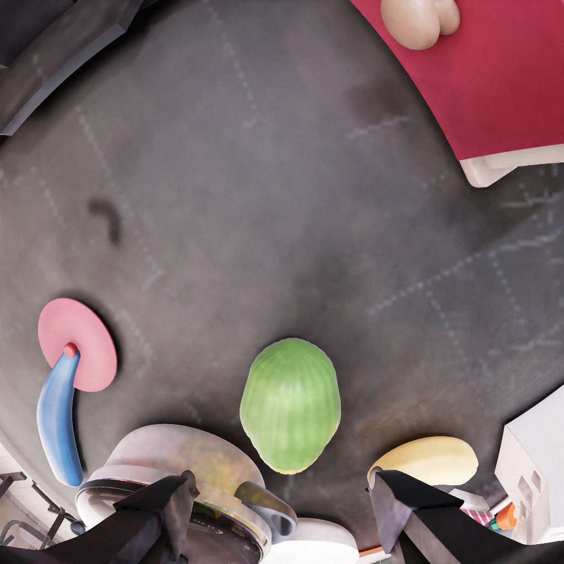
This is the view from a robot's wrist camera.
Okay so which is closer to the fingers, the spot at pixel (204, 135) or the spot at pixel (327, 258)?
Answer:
the spot at pixel (327, 258)
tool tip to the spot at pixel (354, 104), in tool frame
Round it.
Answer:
0.03 metres right, 0.15 metres up, 0.03 metres forward
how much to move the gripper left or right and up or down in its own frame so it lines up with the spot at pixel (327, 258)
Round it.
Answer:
0.02 metres right, 0.08 metres up
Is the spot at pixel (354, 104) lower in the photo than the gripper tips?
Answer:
no
